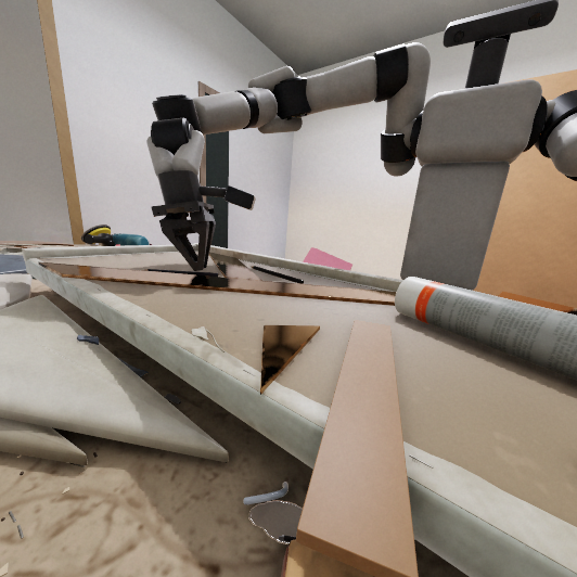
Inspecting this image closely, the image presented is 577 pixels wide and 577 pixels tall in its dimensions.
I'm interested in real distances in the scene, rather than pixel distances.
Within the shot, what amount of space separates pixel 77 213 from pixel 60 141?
415mm

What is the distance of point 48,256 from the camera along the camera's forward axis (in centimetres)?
49.0

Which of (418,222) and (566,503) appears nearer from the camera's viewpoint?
(566,503)

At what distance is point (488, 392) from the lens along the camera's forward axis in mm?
166

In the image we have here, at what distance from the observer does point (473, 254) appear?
0.563 metres

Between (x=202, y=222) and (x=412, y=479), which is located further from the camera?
(x=202, y=222)

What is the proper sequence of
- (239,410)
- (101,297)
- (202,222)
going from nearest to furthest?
(239,410) < (101,297) < (202,222)

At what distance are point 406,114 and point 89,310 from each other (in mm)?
711

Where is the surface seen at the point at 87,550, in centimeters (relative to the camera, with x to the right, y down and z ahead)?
(-10.0, 13.1, 12.5)

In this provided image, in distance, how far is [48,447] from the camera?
6.62 inches

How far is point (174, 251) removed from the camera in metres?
0.679

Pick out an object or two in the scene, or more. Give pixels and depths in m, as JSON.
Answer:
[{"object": "pale triangular slab", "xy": [5, 368], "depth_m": 0.205}, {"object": "brown wood strip", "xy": [358, 529], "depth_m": 0.079}, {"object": "broken glasses", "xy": [273, 518], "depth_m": 0.139}, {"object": "pale pointed slab", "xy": [53, 444], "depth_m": 0.169}, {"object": "small triangular panel", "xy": [280, 342], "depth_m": 0.208}]

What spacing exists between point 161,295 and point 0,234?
1.914 metres

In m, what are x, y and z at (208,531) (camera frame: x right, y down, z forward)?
(-0.043, 0.133, 0.135)

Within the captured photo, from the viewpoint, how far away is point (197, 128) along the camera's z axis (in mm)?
445

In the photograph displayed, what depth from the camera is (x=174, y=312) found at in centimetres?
26.7

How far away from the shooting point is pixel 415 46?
530 mm

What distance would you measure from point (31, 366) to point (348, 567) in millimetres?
264
